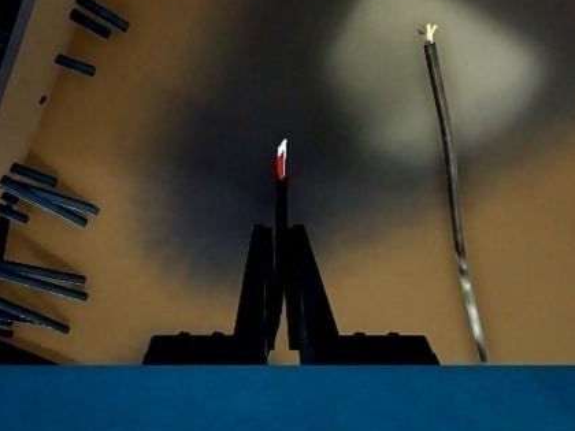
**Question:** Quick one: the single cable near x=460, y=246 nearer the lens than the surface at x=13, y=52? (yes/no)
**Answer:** No

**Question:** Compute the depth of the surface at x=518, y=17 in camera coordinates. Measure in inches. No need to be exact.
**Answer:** 7

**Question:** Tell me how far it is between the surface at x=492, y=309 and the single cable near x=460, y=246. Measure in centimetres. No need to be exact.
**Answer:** 4

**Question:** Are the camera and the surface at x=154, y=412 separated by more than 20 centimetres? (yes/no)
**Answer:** No

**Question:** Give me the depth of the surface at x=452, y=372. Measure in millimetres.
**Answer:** 103

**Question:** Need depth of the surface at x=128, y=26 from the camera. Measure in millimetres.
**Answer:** 179

